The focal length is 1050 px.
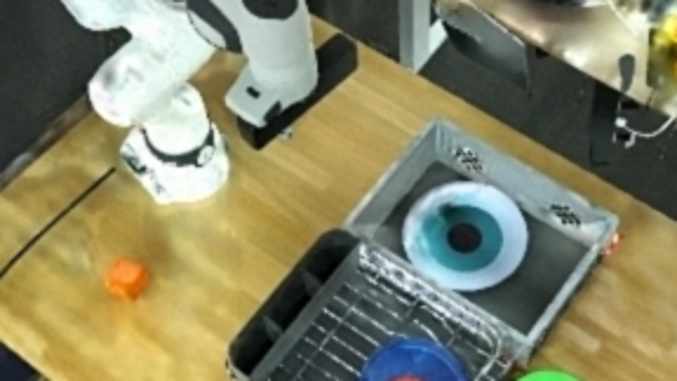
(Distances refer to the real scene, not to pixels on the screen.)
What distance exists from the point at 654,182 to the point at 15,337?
1.747 meters

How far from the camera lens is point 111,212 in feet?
6.631

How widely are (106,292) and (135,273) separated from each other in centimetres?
8.2

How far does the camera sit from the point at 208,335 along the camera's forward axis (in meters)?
1.875

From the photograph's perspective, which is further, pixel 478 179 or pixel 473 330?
pixel 478 179

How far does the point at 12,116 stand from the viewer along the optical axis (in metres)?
2.034

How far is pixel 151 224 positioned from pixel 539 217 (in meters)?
0.729

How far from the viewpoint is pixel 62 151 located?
82.79 inches

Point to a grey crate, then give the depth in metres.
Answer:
(525, 304), 1.859 metres

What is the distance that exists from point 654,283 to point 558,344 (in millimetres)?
214

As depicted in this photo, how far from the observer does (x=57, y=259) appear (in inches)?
77.78

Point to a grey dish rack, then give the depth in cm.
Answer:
(400, 276), 180.7 cm

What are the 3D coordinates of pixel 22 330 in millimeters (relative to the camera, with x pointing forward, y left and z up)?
(1905, 572, -253)

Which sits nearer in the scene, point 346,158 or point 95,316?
point 95,316

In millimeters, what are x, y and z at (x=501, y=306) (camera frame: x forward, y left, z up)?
(1859, -290, -206)

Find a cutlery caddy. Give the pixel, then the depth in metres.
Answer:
[285,309], 1.807 metres

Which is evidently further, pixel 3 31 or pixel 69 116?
pixel 69 116

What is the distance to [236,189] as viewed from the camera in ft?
6.659

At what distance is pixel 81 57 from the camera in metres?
2.113

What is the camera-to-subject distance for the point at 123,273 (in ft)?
6.210
